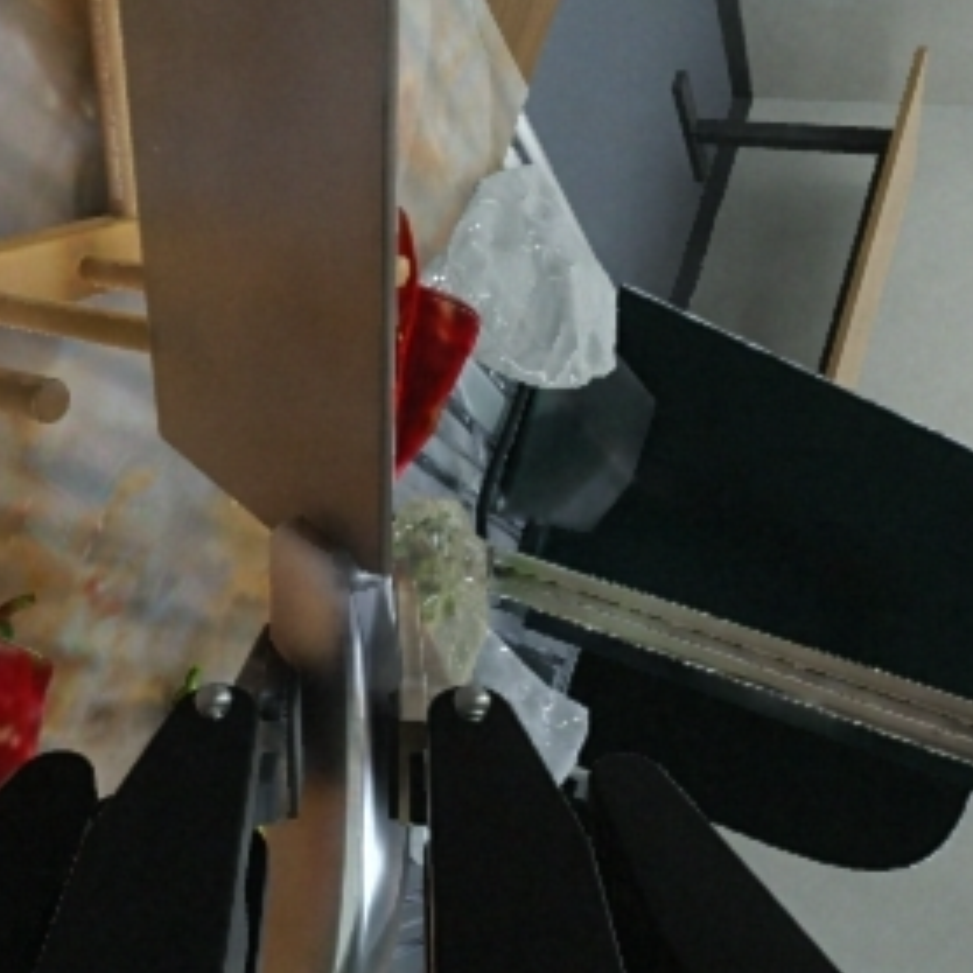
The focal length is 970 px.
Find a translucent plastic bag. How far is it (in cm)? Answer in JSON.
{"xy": [526, 232], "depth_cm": 53.4}
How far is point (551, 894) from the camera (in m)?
0.101
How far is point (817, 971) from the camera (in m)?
0.096
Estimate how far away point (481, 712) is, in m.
0.126
